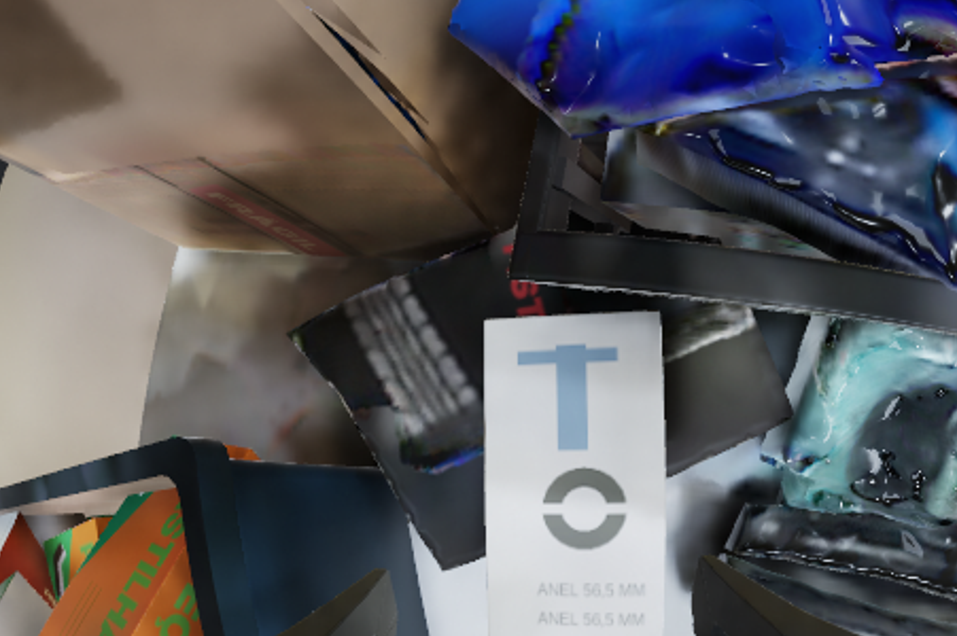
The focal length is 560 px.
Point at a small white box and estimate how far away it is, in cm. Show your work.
Pixel: (571, 403)
Endpoints: (486, 526), (666, 523)
Apparent size = √((666 - 486)² + (526 - 523)²) = 180 px
Physical size ≈ 4.9 cm
Depth = focal length · physical size / apparent size = 560 · 4.9 / 180 = 15.2 cm
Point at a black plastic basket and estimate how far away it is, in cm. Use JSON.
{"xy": [597, 257], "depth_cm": 11.5}
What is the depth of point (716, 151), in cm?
11.0
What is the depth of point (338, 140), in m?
0.128
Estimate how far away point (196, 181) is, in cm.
16.6
